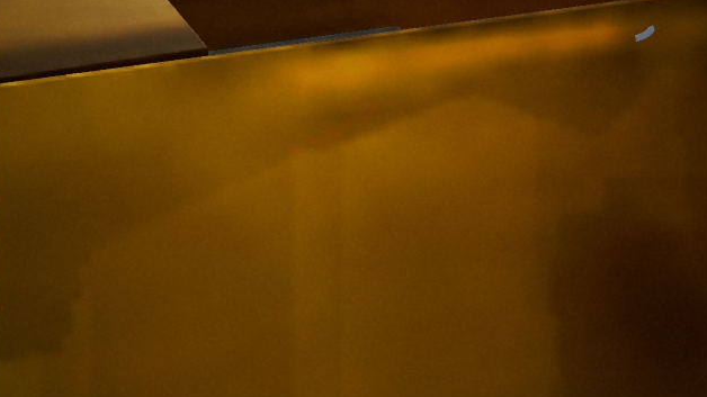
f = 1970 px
What's the distance from my viewpoint to the surface at (171, 181), in cm? Return JSON.
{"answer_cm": 53.3}

Between the surface at (113, 337) and the surface at (171, 181), what's the distance, in cm? Return JSON.
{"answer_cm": 4.8}

Depth estimate for the surface at (620, 210), please. [cm] Return JSON.
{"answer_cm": 57.5}

How far does the camera sit from the surface at (21, 322), in cm? Return JSON.
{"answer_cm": 53.6}

Looking at this photo, what's the depth of the surface at (122, 214), in cm? Return JSON.
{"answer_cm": 53.2}

How far into the scene is the surface at (113, 337), counting from the camera, in cm? Return JSON.
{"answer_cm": 54.5}

Determine whether the surface at (649, 313) is located at a distance greater than 25 cm from the camera. Return JSON.
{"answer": true}

